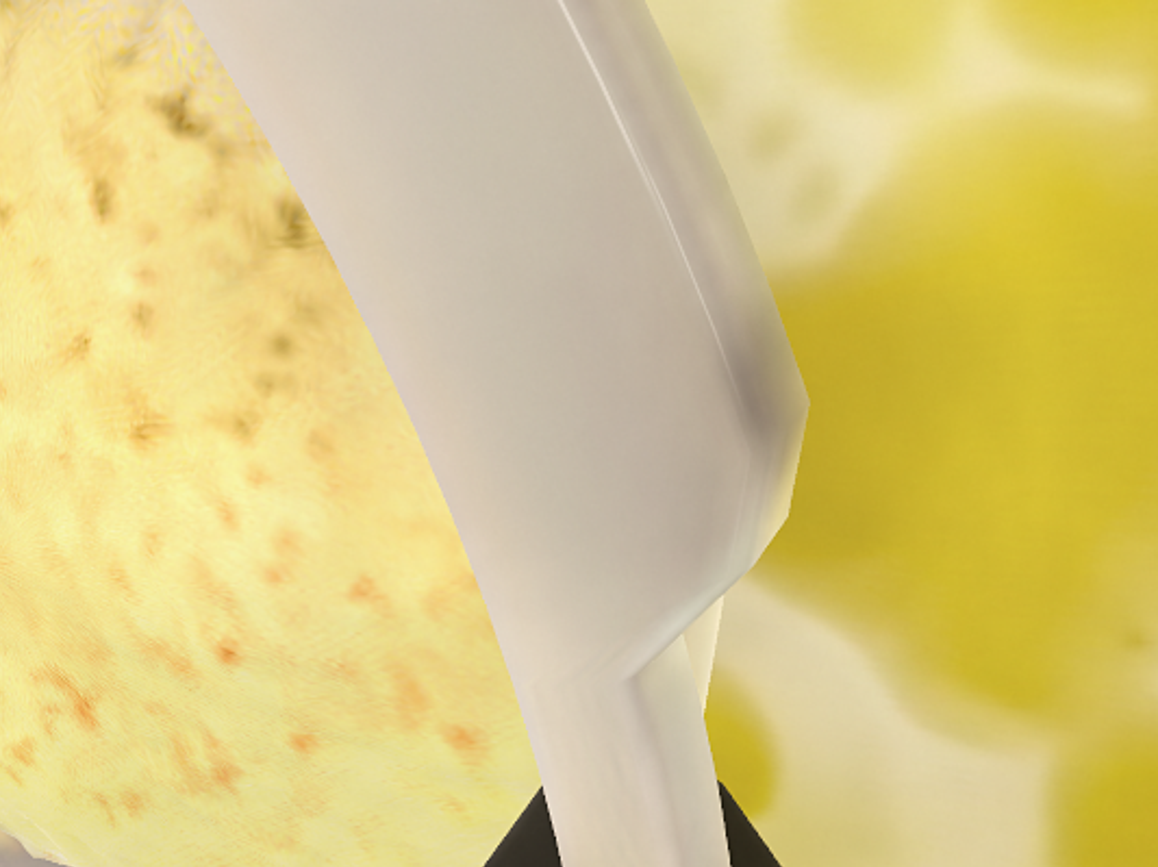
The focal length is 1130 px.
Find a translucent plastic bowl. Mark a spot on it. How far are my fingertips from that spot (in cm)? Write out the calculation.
Where the fingertips would meet: at (632, 824), depth ≈ 11.2 cm
Translucent plastic bowl: at (539, 381), depth ≈ 5.9 cm
Ahead = object depth − fingertip depth = 5.9 − 11.2 = -5.3 cm
Right of the fingertips ≈ -0.7 cm
Down from the fingertips ≈ -4.1 cm
Total distance = √(ahead² + right² + down²) = √((-5.3)² + (-0.7)² + (-4.1)²) = 6.7 cm
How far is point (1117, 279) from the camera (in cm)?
17.4
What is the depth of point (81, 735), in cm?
19.0
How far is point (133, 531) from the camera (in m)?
0.157
